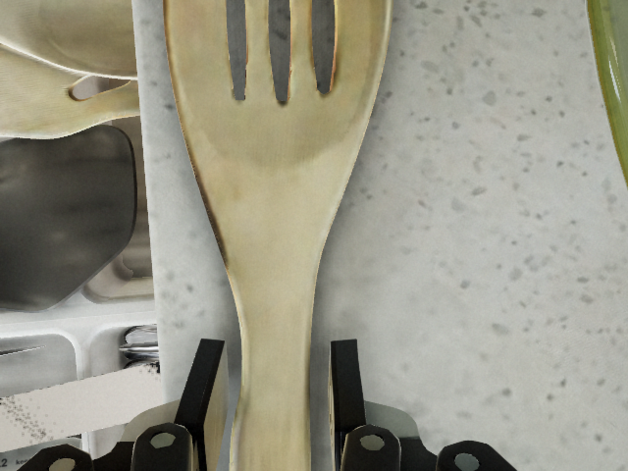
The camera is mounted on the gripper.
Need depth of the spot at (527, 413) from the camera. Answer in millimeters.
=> I'd estimate 195 millimeters.
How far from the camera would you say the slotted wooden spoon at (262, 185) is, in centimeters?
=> It's about 16.5 centimeters away.
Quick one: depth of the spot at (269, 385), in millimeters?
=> It's 169 millimeters away.
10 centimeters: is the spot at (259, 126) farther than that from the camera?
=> yes
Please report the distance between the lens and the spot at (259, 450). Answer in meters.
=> Around 0.169 meters.
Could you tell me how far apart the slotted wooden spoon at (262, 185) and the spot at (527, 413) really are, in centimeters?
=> Close to 10.9 centimeters.
